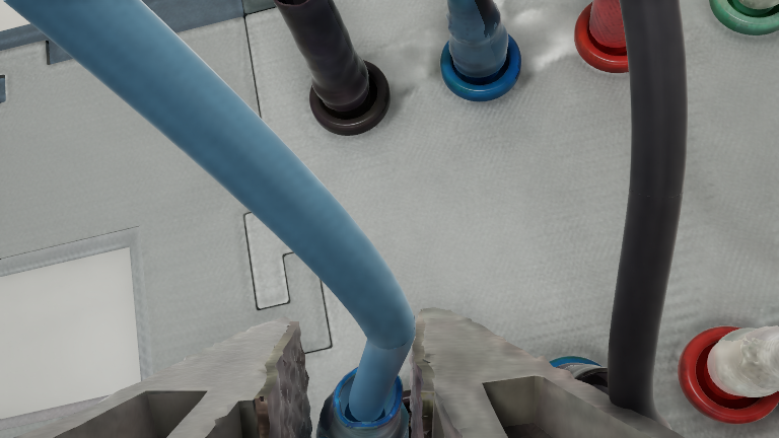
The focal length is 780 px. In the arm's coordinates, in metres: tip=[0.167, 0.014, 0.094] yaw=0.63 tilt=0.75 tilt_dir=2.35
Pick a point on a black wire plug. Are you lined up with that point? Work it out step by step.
Black wire plug: at (316, 29)
Spot straight below the gripper: (409, 409)
Offset right in the image ≈ -0.010 m
Offset up in the image ≈ 0.048 m
Image right, in the arm's axes = (cos(yaw), sin(yaw)) = (cos(0.63), sin(0.63)) = (0.808, 0.589)
Image up, in the arm's axes = (-sin(yaw), cos(yaw)) = (-0.589, 0.808)
Move = offset right × image right + offset up × image up = -0.010 × (0.808, 0.589) + 0.048 × (-0.589, 0.808) = (-0.036, 0.033) m
Target = tip + move = (0.167, 0.014) + (-0.036, 0.033) = (0.131, 0.047) m
Distance to move = √((-0.036)² + 0.033²) = 0.049 m
Lined up (within 0.02 m)? 0.049 ≥ 0.02, so no
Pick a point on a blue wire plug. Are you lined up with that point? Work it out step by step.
Blue wire plug: at (478, 25)
Spot straight below the gripper: (409, 409)
Offset right in the image ≈ 0.012 m
Offset up in the image ≈ 0.052 m
Image right, in the arm's axes = (cos(yaw), sin(yaw)) = (cos(0.63), sin(0.63)) = (0.808, 0.589)
Image up, in the arm's axes = (-sin(yaw), cos(yaw)) = (-0.589, 0.808)
Move = offset right × image right + offset up × image up = 0.012 × (0.808, 0.589) + 0.052 × (-0.589, 0.808) = (-0.021, 0.049) m
Target = tip + move = (0.167, 0.014) + (-0.021, 0.049) = (0.146, 0.063) m
Distance to move = √((-0.021)² + 0.049²) = 0.053 m
Lined up (within 0.02 m)? 0.053 ≥ 0.02, so no
